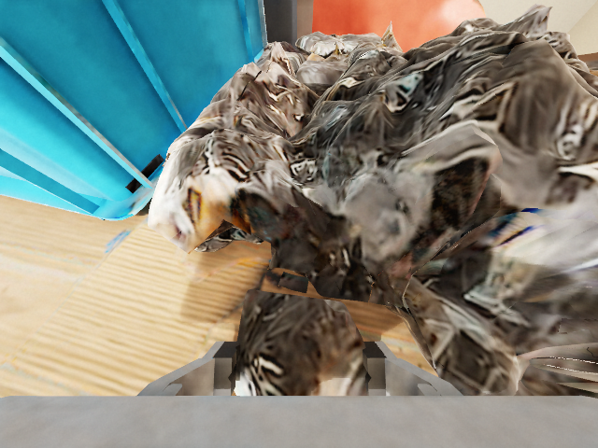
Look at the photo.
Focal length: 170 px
the surface at (262, 374) camera depth = 82 millimeters.
the packet at (345, 277) camera depth = 110 millimeters.
the surface at (176, 52) camera depth = 169 millimeters.
the surface at (163, 48) camera depth = 157 millimeters.
